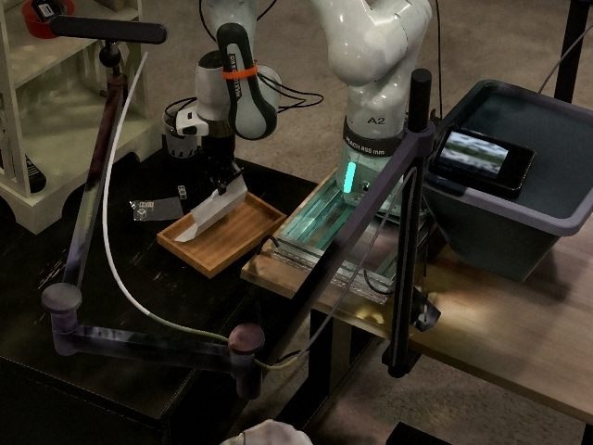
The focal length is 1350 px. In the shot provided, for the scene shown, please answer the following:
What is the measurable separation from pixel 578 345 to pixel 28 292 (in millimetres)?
1208

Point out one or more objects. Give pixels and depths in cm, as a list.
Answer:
- wooden tray wall [164,242]: 303.8 cm
- white paper [204,213]: 297.2 cm
- clear packet [148,208]: 312.5 cm

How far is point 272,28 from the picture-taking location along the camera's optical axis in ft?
14.39

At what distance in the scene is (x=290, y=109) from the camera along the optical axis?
4065mm

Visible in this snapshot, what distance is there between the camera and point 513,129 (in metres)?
2.50

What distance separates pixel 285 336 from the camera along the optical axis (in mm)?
1777

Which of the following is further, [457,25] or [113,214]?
[457,25]

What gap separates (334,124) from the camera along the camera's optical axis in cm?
401.5

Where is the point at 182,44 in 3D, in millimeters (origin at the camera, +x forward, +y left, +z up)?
(4308, 366, 570)

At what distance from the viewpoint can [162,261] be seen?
3016 millimetres

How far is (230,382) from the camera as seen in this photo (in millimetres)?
3231

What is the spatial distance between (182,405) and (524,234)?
3.687ft

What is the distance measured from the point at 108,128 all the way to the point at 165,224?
1.15 metres

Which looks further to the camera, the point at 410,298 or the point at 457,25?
the point at 457,25

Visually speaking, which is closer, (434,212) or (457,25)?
(434,212)

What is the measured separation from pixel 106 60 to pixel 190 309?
0.99m

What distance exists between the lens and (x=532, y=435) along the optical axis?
3.17 m

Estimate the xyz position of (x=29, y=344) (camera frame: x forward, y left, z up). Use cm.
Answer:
(282.3, 56.0, -25.5)
